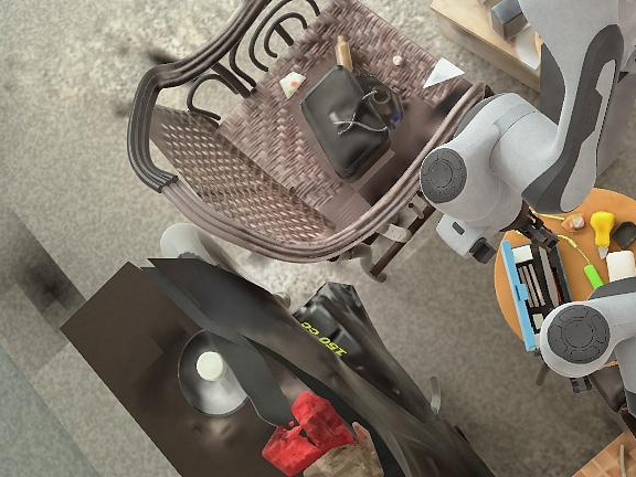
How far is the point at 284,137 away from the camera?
2.117 m

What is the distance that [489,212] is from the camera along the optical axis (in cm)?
115.0

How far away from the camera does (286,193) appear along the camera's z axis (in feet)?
6.409

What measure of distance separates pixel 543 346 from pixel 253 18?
1.182m

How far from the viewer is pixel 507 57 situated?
2263 millimetres

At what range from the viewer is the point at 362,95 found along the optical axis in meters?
2.002

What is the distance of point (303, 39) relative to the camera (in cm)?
215.1

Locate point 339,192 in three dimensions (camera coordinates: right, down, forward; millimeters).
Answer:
(51, -109, 2059)

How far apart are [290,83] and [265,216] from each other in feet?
1.549

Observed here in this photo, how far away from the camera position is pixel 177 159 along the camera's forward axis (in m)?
1.767

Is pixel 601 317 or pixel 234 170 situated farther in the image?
pixel 234 170

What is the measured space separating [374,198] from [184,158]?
1.567 ft

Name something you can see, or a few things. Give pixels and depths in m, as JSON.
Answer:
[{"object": "blue tool case", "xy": [519, 293], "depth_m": 1.394}, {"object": "wicker chair", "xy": [229, 163], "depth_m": 1.936}, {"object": "dark grey-green case", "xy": [356, 158], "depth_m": 1.978}]

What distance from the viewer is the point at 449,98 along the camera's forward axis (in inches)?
80.14

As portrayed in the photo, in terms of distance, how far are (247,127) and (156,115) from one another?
11.60 inches

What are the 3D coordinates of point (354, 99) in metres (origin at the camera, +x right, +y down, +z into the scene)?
(0.086, -0.321, 2.001)

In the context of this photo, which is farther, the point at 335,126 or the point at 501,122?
the point at 335,126

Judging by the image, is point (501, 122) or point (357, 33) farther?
point (357, 33)
